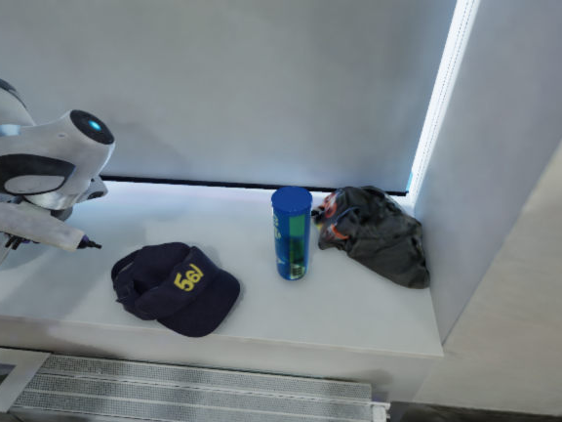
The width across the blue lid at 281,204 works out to 8cm.
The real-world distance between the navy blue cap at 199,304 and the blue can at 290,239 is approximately 21cm.
